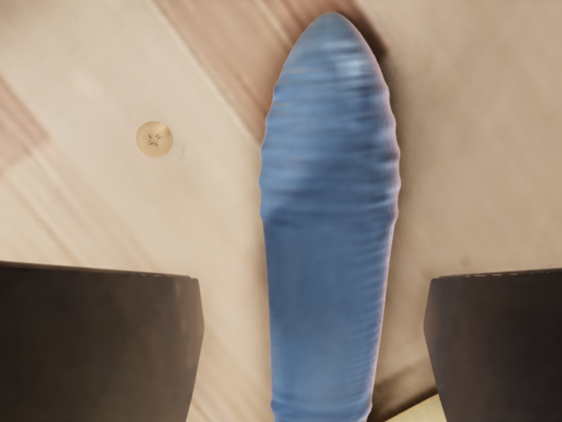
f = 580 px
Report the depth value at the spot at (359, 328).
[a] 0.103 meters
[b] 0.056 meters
[a] 0.103 meters

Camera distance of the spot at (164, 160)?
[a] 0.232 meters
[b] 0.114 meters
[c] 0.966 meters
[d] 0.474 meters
[b] 0.114 meters

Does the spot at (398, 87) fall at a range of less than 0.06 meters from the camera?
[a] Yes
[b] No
[b] No

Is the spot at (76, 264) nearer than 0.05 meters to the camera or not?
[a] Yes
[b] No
[b] No

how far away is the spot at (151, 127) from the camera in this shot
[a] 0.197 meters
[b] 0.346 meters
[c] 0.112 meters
[c] 0.112 meters

